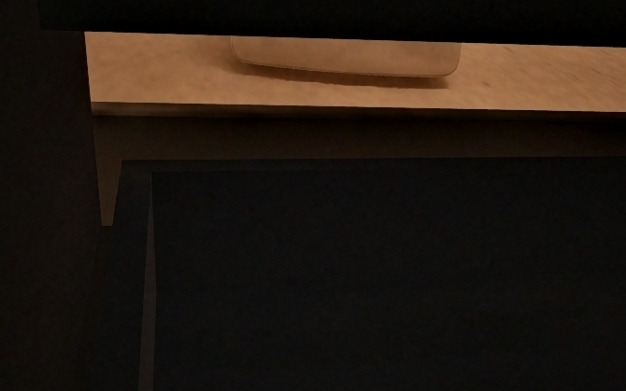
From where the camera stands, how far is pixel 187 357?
398mm

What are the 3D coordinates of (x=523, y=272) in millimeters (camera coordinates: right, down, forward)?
(156, 57, 496)

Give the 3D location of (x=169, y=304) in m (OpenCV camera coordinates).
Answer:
(-0.092, 0.070, 0.437)

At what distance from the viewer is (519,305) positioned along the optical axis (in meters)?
0.47

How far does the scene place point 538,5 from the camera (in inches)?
7.79

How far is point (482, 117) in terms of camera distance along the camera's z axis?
1.462ft

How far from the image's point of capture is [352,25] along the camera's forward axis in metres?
0.19

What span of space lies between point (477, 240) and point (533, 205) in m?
0.04

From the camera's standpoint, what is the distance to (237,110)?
16.41 inches

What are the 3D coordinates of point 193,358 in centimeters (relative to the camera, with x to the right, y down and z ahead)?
(-7.0, 9.6, 39.8)

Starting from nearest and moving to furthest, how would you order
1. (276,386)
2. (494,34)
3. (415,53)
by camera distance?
(494,34), (276,386), (415,53)

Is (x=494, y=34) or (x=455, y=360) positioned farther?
(x=455, y=360)

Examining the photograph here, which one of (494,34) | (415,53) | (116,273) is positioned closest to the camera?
(494,34)

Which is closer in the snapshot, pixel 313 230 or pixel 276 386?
pixel 276 386

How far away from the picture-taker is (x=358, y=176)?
428 millimetres

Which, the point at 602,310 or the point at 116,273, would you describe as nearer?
the point at 116,273

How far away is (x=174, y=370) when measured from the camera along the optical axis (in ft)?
1.27

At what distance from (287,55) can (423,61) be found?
0.729ft

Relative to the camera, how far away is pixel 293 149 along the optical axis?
0.43 meters

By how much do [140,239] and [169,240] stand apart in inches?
3.43

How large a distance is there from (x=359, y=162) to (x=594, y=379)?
196 millimetres

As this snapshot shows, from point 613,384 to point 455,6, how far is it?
0.31m
